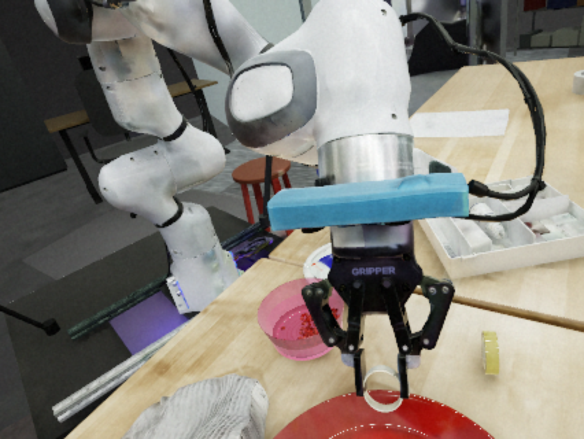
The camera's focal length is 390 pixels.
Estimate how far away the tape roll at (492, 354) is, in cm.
39.9
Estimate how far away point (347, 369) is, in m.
0.475
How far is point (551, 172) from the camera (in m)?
0.800
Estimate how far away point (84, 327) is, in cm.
95.6
